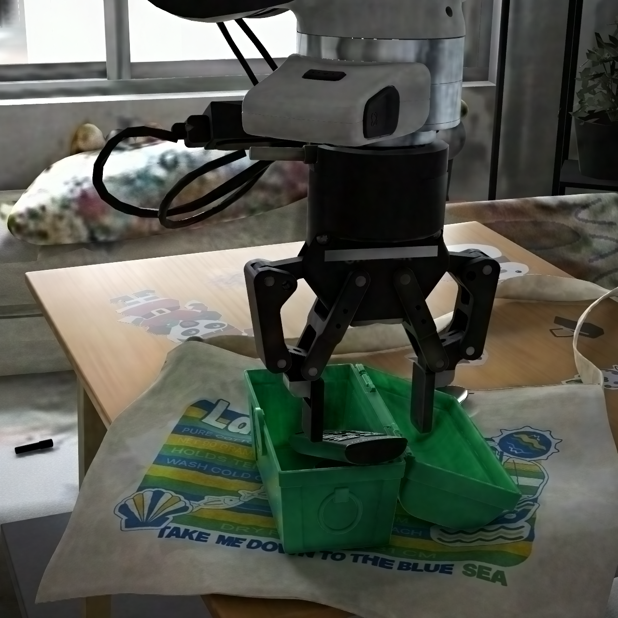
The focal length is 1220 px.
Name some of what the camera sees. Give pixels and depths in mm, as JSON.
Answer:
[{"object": "black remote control", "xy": [390, 446], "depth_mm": 693}]

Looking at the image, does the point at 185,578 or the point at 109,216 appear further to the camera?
the point at 109,216

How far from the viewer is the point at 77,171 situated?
7.965 feet

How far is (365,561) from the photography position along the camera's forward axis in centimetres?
72.2

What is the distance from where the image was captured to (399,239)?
63.2 centimetres

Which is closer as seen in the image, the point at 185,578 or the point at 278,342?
the point at 278,342

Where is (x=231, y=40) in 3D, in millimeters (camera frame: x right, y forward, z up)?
(-58, 918, 203)

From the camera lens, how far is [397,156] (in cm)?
61.7

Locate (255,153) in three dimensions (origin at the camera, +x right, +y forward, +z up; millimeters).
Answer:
(-28, 634, 81)

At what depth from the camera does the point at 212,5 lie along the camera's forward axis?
0.599 meters

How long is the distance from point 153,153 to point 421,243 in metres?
1.859

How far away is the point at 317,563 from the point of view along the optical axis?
2.358ft

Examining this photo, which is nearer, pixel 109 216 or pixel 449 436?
pixel 449 436

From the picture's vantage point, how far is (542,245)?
2170 mm

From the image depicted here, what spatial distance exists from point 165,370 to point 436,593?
31.9 centimetres

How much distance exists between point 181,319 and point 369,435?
0.388 metres

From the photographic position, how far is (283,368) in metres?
0.661

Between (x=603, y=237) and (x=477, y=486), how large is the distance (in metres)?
1.612
